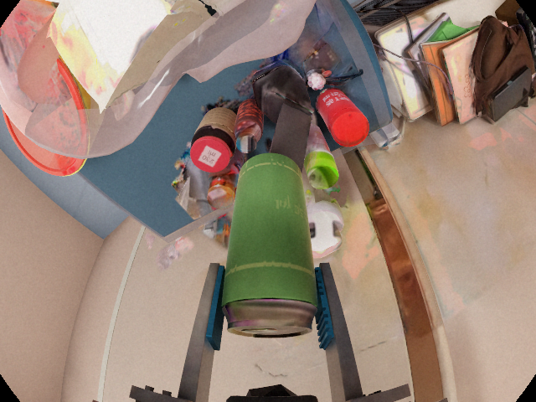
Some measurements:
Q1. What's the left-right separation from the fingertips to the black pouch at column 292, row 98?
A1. Right: 1.1 in

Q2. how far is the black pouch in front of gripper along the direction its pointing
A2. About 7.4 in

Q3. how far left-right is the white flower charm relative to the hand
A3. Right: 2.5 in

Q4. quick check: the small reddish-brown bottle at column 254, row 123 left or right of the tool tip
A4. Left

